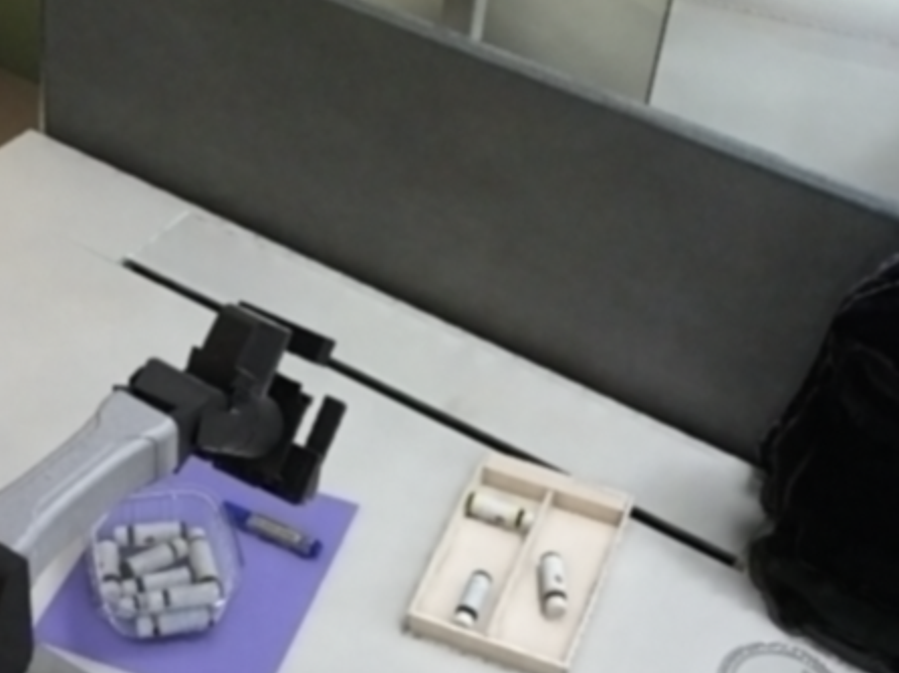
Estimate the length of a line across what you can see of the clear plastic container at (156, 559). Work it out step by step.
Actual span ≈ 16.6 cm
Edges: (88, 570), (241, 542)
Span in pixels = √((241 − 88)² + (570 − 542)²) = 156 px
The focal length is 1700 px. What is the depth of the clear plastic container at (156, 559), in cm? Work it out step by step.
Depth = focal length × actual span ÷ span in pixels = 1700 × 16.6 ÷ 156 = 180.9 cm
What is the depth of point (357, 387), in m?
2.138
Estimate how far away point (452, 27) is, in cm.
246.1
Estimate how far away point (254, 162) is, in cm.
231.5
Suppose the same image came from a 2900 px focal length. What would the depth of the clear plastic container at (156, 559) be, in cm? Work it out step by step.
Depth = focal length × actual span ÷ span in pixels = 2900 × 16.6 ÷ 156 = 308.6 cm
